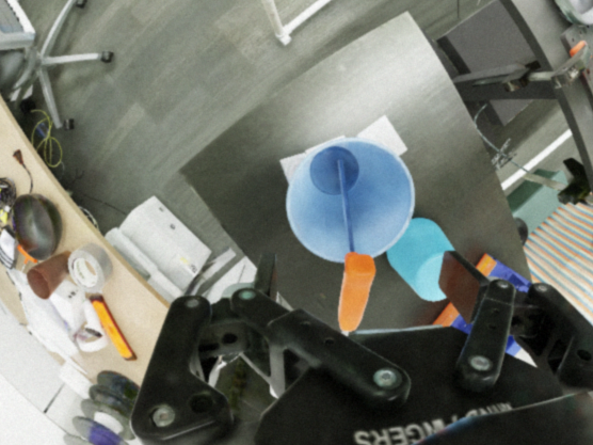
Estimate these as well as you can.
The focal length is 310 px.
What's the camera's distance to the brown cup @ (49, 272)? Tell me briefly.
About 551 mm.
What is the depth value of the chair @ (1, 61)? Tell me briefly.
About 648 mm.
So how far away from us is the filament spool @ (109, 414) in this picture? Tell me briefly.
Approximately 683 mm.
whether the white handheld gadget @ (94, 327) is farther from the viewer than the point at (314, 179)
Yes
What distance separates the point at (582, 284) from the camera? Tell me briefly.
About 812 mm.
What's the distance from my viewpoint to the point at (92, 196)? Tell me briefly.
Somewhere near 1361 mm.
